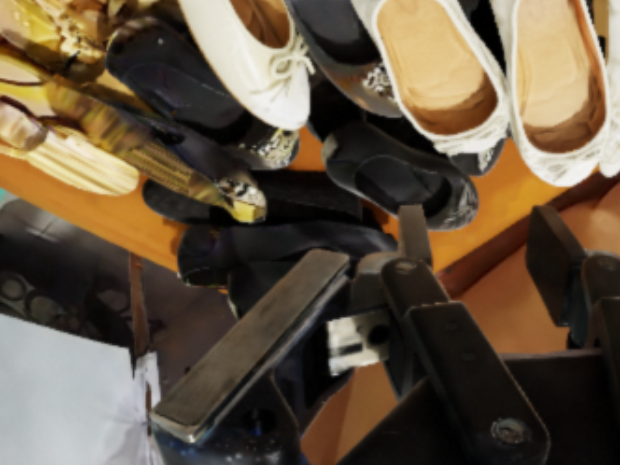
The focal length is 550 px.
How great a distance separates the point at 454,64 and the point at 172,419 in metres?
0.380

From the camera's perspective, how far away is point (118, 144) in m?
0.467

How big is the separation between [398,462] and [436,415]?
0.039 feet

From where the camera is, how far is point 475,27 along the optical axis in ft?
1.389

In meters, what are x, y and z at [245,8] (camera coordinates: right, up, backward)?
(-0.051, 0.169, -0.390)

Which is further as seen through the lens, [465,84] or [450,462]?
[465,84]

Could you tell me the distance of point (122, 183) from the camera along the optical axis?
1.735 ft

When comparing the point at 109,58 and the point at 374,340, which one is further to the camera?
the point at 109,58

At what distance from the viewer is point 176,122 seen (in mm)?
458

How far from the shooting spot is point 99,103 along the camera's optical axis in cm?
41.4

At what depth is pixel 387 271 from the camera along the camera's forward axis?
4.79 inches

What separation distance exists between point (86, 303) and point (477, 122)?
1.812m

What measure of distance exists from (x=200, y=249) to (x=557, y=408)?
0.491 meters

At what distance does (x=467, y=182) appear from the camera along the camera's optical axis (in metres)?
0.569

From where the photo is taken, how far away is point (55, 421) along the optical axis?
70.2 centimetres

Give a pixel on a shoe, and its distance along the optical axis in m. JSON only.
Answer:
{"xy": [90, 122], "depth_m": 0.435}

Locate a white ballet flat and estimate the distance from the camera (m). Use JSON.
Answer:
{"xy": [467, 107], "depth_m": 0.442}

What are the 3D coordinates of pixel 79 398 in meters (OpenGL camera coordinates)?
(-0.350, -0.248, -0.749)
